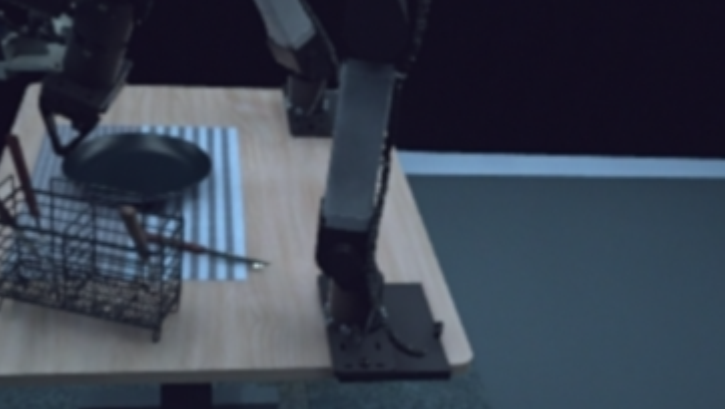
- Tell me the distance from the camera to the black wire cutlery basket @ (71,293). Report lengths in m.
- 1.15 metres.
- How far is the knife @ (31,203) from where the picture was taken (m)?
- 1.16 metres.
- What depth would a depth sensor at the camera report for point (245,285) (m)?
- 1.27 metres.
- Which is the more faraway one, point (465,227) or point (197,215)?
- Point (465,227).
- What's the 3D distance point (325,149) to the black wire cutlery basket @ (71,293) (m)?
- 0.58 metres.
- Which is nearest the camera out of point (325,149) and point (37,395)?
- Point (325,149).
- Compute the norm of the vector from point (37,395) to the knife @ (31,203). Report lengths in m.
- 1.02 metres.
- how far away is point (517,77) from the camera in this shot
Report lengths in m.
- 3.03 metres.
